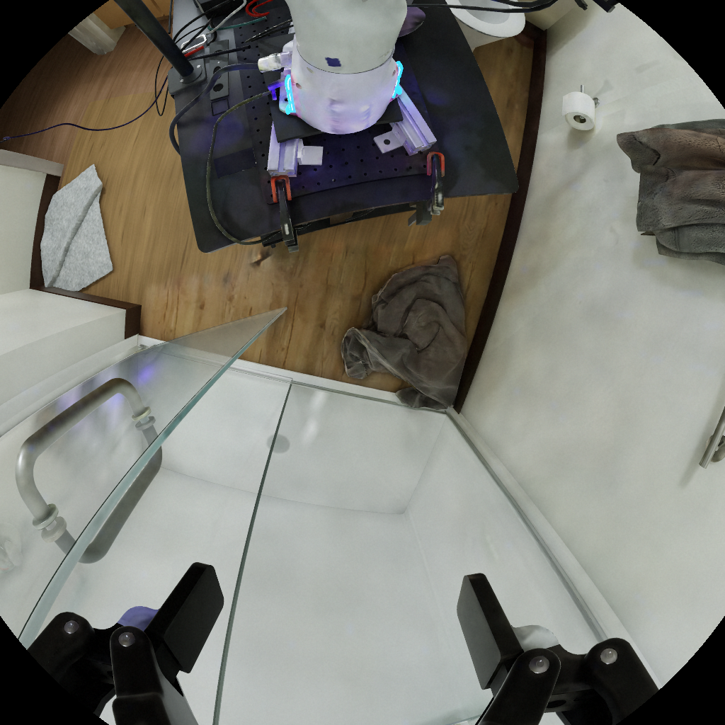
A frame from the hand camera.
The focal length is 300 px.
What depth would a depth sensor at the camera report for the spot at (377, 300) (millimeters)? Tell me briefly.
Its depth is about 1170 mm.
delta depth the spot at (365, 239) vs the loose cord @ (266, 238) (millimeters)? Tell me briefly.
The gap is 692 mm.
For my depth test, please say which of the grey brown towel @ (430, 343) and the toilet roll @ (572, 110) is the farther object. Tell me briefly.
That would be the grey brown towel.
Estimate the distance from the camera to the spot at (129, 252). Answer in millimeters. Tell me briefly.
Roughly 1042 mm.
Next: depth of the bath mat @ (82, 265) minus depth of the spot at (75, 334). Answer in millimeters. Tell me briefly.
Just about 290 mm.
